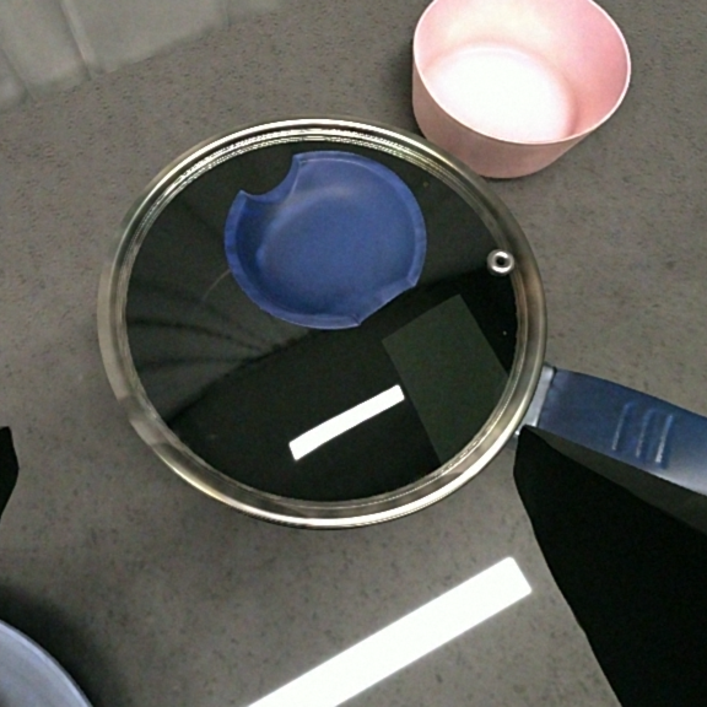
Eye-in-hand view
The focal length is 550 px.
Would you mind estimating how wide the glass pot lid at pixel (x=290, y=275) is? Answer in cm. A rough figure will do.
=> It's about 17 cm across.
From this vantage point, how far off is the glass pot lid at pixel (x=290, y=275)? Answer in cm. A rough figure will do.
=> Estimated at 17 cm.
